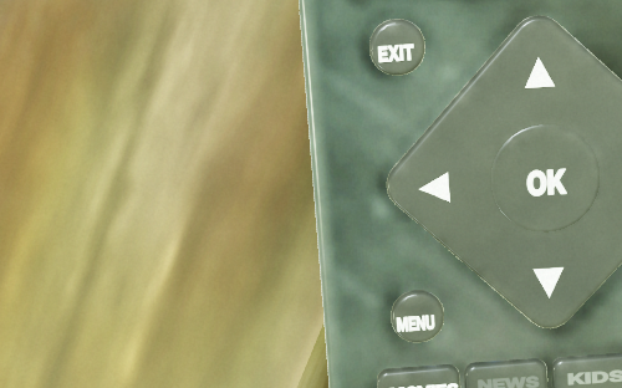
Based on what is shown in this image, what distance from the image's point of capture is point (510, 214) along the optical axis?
0.156m

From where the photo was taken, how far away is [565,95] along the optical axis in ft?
0.503

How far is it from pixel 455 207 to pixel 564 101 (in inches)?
0.68

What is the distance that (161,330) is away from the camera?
0.214 metres

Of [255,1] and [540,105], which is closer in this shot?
[540,105]

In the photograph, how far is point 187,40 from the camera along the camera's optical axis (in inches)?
8.53

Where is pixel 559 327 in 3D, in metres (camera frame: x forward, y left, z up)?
(0.160, -0.029, -0.016)

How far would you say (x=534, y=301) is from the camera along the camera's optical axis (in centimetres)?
15.8

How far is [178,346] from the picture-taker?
0.211 metres

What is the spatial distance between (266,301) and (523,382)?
0.050m

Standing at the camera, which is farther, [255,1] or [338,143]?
[255,1]

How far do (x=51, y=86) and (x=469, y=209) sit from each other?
0.108 m

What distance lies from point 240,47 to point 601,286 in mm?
74

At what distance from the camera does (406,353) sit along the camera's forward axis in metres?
0.161

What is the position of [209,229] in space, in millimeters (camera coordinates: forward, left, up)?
(209, 15, -5)

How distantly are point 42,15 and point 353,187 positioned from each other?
10.7cm

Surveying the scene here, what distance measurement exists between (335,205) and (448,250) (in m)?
0.014

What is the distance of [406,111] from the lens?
6.10 inches

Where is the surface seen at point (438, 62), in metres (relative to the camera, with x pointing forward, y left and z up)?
(0.154, -0.014, 0.015)

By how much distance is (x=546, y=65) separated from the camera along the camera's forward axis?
0.153 metres
